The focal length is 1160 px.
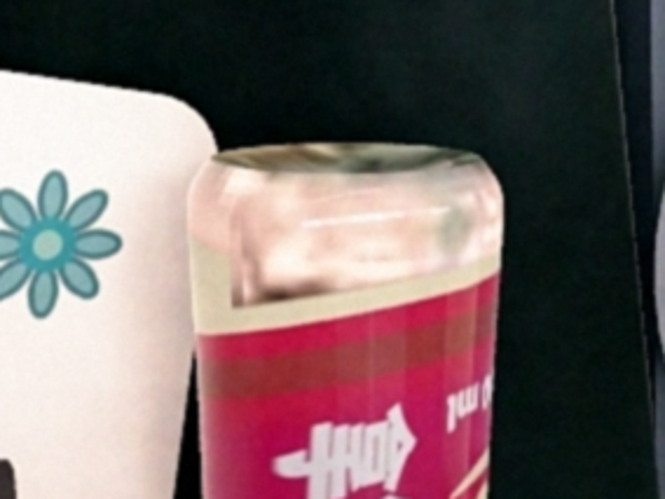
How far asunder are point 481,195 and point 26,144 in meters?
0.085

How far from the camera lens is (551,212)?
0.260m

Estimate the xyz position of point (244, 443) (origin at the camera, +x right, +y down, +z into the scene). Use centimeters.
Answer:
(-1.5, 3.3, 19.8)

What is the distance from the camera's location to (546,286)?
263 millimetres

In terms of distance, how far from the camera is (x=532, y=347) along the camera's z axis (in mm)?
264

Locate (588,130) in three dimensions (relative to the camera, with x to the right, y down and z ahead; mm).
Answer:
(58, -27, 259)

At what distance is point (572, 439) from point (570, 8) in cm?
10.0

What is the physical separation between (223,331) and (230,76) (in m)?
0.059

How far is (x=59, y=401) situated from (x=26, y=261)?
29 mm

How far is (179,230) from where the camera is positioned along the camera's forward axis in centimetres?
22.8

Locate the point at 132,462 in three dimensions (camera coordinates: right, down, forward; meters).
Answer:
(-0.040, 0.043, 0.234)

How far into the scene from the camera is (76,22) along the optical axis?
21.8 centimetres

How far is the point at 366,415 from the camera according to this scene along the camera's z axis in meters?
0.190

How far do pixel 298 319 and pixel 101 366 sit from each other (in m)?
0.058

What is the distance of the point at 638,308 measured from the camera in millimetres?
273

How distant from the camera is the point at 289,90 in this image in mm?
234

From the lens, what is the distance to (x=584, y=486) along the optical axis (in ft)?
0.905
